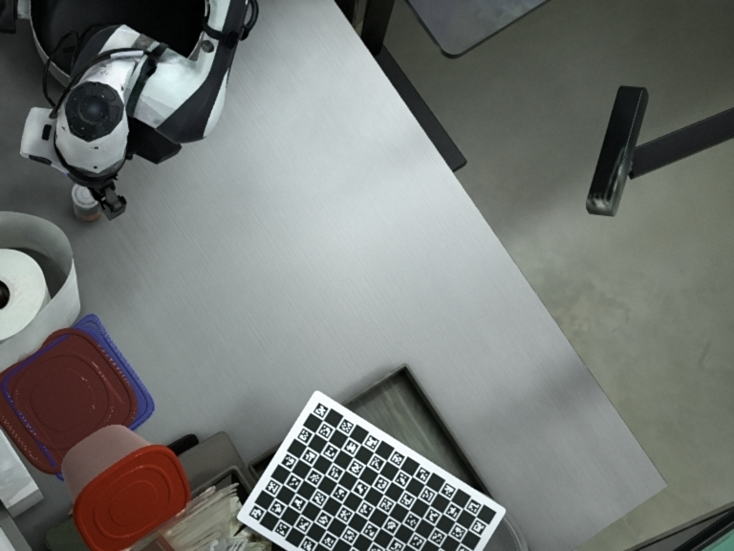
<question>I'd like the distance from the camera to the surface at <195, 17>.</question>
<answer>10.8 feet</answer>
<question>Calculate the distance from the red lid near <75, 366> to the surface at <658, 317>.</question>
<answer>4.7 feet</answer>
<question>Check whether the surface at <26, 334> lies at a greater depth than the surface at <470, 180>. Reply YES or NO.</question>
<answer>NO</answer>
<question>In this picture, how far from the camera is the surface at <596, 224>?</question>
<answer>13.9 feet</answer>
<question>From where this photo was taken, how far away is the red lid near <75, 366>?</question>
<answer>10.1 feet</answer>
<question>Is the surface at <658, 317> or the surface at <267, 33> the nearer one?</question>
<answer>the surface at <267, 33></answer>
